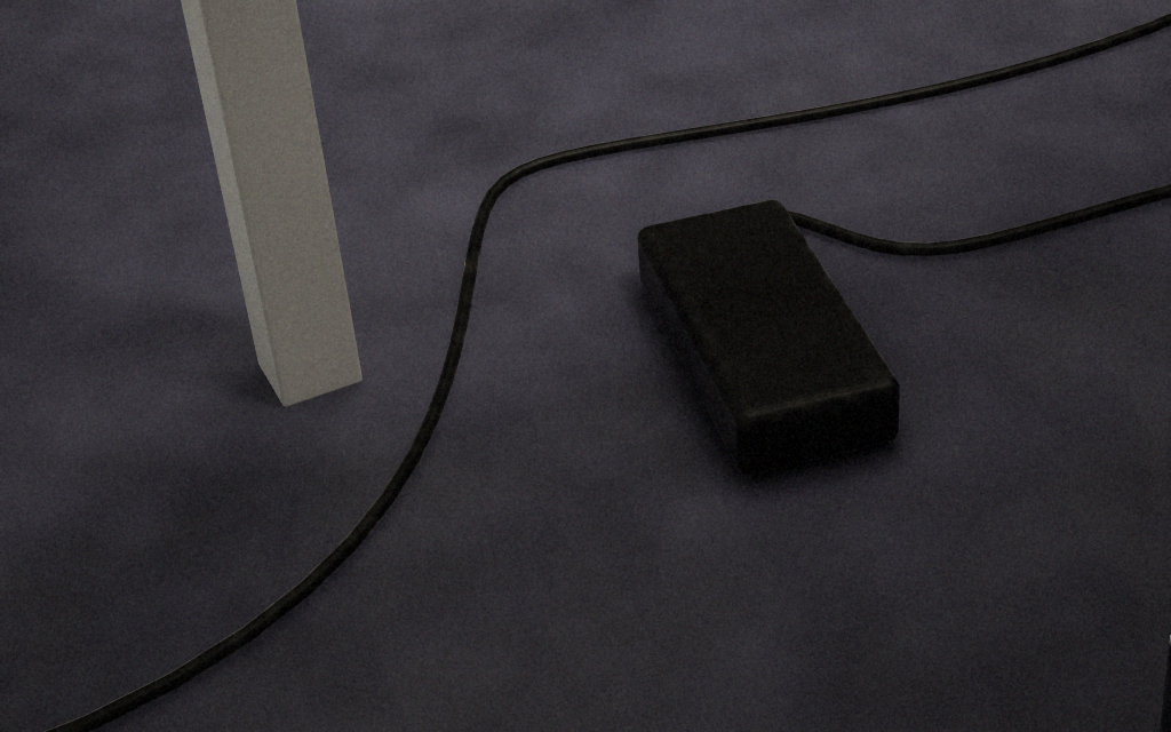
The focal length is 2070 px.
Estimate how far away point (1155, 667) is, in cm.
79.9
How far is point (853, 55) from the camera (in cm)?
118.7
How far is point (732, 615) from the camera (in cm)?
83.8
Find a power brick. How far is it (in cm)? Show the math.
Location: (746, 294)
Opposite edges: (689, 374), (841, 295)
Apparent size = √((841 − 689)² + (374 − 295)²) = 171 px
Physical size ≈ 7.8 cm
Depth = focal length × physical size / apparent size = 2070 × 7.8 / 171 = 94.4 cm
